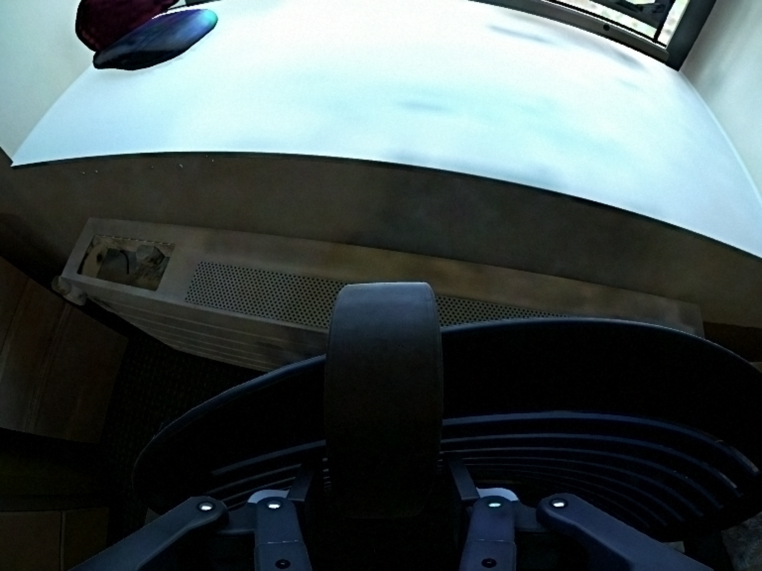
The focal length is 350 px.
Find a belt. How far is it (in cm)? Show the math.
Pixel: (361, 439)
Edge pixels: (324, 400), (443, 400)
Apparent size = 443 - 324 = 119 px
Actual size: about 3.7 cm
Distance from the camera = focal length * actual size / apparent size = 350 * 3.7 / 119 = 10.9 cm
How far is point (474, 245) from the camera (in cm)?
40.8
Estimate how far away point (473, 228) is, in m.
0.378
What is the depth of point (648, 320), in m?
0.410
